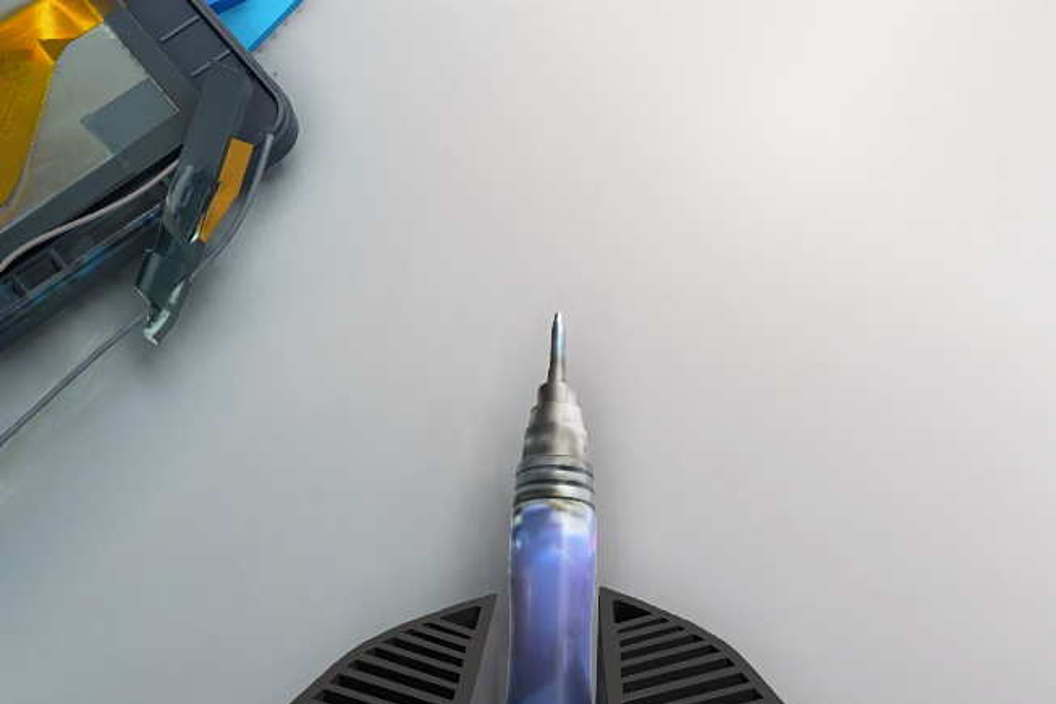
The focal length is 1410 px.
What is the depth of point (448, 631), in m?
0.159
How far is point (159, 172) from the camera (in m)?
0.208
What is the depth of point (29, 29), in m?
0.214
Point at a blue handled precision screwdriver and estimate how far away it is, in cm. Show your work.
Position in the image: (560, 447)
Opposite edges: (509, 544), (596, 545)
Size in pixels = √((596 - 509)² + (545 - 544)²) = 87 px
Real size ≈ 1.1 cm
Distance = focal length × real size / size in pixels = 1410 × 1.1 / 87 = 17.8 cm
